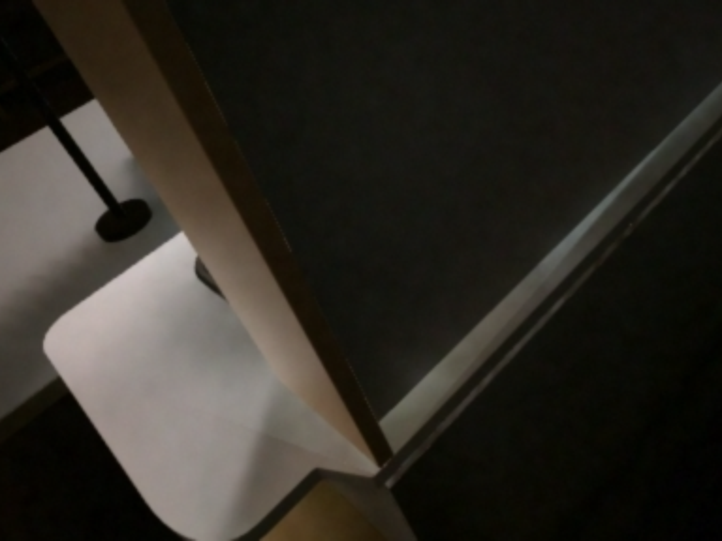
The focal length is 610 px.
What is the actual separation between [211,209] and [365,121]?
0.232ft

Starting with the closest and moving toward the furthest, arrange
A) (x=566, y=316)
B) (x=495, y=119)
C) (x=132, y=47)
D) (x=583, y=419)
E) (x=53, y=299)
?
(x=132, y=47) → (x=495, y=119) → (x=566, y=316) → (x=583, y=419) → (x=53, y=299)

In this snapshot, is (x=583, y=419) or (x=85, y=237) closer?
(x=583, y=419)

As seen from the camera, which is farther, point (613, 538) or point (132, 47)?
point (613, 538)

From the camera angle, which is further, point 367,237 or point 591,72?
point 591,72

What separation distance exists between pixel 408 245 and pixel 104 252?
1.877ft

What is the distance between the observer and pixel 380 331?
29.9cm

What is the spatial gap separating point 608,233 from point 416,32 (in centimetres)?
20.3

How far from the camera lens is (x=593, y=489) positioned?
1.795ft

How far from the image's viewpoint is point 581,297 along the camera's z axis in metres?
0.377

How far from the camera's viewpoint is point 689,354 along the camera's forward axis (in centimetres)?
59.0

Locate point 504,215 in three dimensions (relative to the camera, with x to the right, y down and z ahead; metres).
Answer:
(0.079, -0.030, 0.331)

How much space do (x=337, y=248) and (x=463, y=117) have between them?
8.6 centimetres

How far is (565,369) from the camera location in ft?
1.318

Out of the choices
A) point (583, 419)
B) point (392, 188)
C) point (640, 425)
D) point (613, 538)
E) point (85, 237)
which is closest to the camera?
point (392, 188)

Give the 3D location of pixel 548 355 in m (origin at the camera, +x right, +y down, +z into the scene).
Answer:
(0.117, 0.054, 0.377)

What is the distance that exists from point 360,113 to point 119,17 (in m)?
0.101

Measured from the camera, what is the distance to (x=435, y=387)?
33.2 cm

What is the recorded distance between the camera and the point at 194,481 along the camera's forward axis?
335 mm

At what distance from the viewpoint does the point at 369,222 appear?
0.266 m

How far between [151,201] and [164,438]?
51.0cm

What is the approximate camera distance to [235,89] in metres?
0.203

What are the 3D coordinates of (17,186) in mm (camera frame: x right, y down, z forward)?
(-524, -128, 961)
